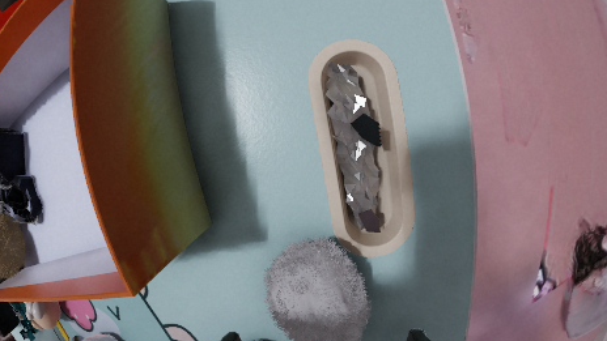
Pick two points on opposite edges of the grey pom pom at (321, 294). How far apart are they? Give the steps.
True size ≈ 4.0 cm
Edge pixels: (283, 330), (354, 265)
Size in the image = sqrt((354 - 283)^2 + (330 - 265)^2) = 96 px
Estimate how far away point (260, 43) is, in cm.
10.4
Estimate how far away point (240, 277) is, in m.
0.136
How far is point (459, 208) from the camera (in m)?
0.127
